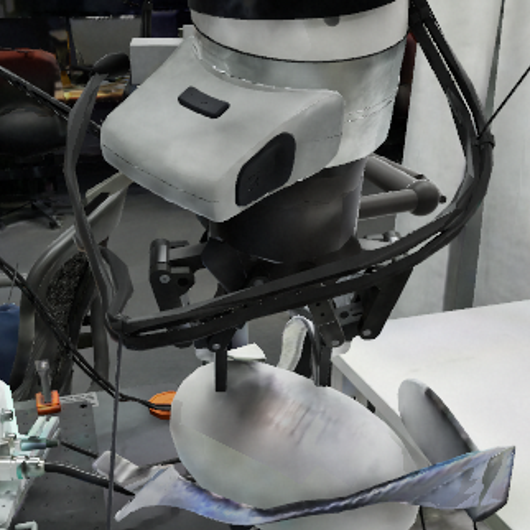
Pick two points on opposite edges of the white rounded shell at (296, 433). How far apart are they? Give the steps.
Physical size ≈ 20.0 cm
Edges: (171, 412), (511, 469)
Size in the image = √((511 − 171)² + (469 − 412)²) = 345 px
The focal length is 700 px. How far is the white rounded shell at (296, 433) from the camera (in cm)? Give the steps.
Depth = focal length × physical size / size in the image = 700 × 20.0 / 345 = 40.6 cm
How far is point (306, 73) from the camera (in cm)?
25.7
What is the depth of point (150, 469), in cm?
33.5
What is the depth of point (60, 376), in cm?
145.2
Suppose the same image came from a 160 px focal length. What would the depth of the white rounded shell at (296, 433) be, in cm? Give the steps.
Depth = focal length × physical size / size in the image = 160 × 20.0 / 345 = 9.3 cm
